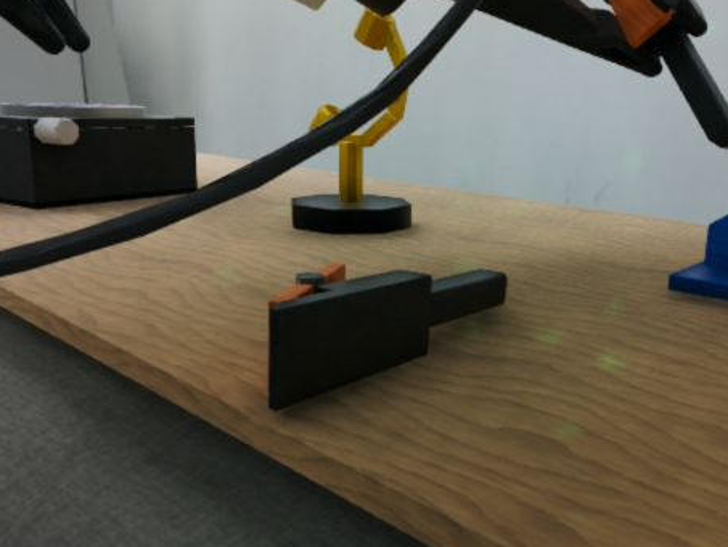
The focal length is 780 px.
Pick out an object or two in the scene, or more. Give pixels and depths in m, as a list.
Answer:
- yellow branching stand [328,219]: 0.296 m
- case [110,163]: 0.369 m

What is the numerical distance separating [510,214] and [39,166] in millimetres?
201

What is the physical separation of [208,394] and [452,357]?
0.05 meters

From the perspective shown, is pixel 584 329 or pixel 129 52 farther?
pixel 129 52

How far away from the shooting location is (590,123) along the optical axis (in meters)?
0.70

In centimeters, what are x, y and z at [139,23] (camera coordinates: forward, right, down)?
(130.8, -35.3, -39.7)

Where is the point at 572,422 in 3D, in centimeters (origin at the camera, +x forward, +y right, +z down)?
(12.7, 3.5, 2.5)

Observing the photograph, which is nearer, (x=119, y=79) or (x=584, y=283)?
(x=584, y=283)

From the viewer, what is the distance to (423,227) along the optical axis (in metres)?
0.32

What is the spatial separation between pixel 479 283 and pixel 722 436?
2.76 inches

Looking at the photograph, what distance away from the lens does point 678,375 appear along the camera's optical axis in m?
0.15

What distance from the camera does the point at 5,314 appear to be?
0.948ft

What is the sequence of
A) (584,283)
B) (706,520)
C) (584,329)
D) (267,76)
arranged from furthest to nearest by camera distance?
(267,76) → (584,283) → (584,329) → (706,520)

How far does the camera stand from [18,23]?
1.174 ft

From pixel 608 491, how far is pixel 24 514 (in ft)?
0.43

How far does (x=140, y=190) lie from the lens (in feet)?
1.26

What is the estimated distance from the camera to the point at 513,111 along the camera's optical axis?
0.76 m

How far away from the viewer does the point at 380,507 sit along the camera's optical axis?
110 millimetres
